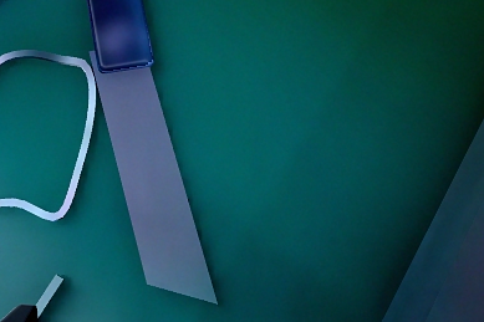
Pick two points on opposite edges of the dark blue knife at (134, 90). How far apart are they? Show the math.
Physical size: about 1.5 cm
Edge pixels: (100, 98), (155, 86)
Size in pixels = sqrt((155 - 100)^2 + (98 - 86)^2) = 56 px
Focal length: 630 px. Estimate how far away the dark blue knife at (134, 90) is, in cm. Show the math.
Depth = focal length * physical size / size in pixels = 630 * 1.5 / 56 = 16.9 cm
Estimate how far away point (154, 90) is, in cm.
17.4
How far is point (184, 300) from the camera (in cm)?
16.0
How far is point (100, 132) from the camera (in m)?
0.173
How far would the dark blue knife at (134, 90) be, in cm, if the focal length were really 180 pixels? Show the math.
Depth = focal length * physical size / size in pixels = 180 * 1.5 / 56 = 4.8 cm
